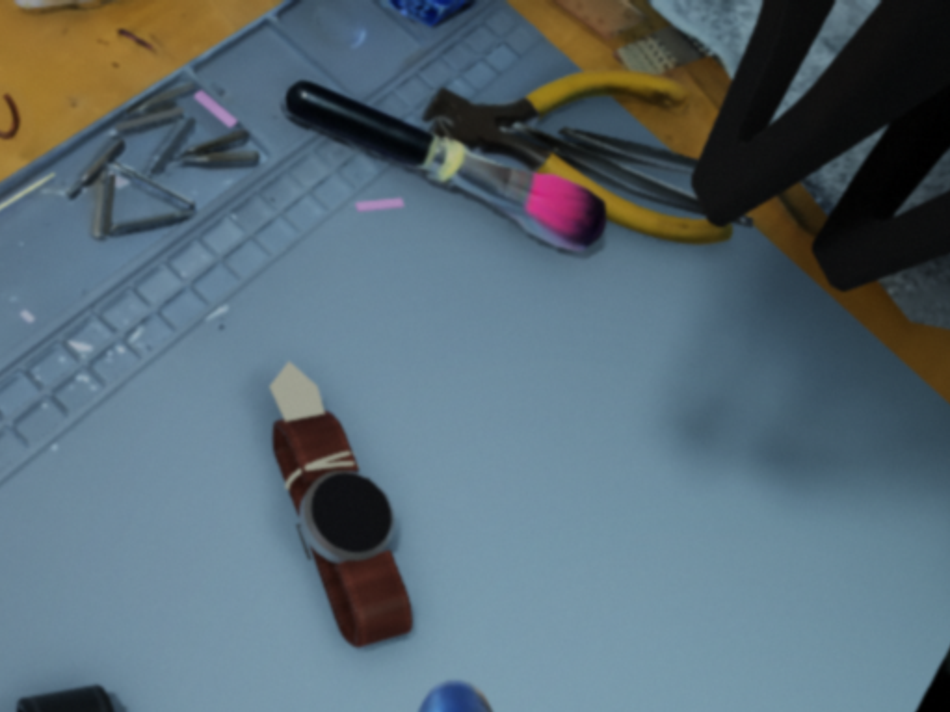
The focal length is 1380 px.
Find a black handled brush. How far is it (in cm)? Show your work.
Location: (566, 203)
Edge pixels: (295, 80), (601, 232)
Size in the image = sqrt((601 - 295)^2 + (232 - 80)^2) = 342 px
True size: about 11.9 cm
Distance = focal length * true size / size in the image = 1380 * 11.9 / 342 = 48.0 cm
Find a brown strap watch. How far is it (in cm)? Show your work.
Location: (369, 599)
Edge pixels: (294, 366), (385, 639)
Size in the image = sqrt((385 - 294)^2 + (639 - 366)^2) = 288 px
True size: about 8.6 cm
Distance = focal length * true size / size in the image = 1380 * 8.6 / 288 = 41.2 cm
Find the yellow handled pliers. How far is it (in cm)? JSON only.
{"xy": [454, 123], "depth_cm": 50.1}
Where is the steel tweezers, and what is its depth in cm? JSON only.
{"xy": [610, 171], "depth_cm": 51.9}
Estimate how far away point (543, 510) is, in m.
0.443
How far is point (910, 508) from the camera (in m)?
0.499
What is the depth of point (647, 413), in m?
0.477
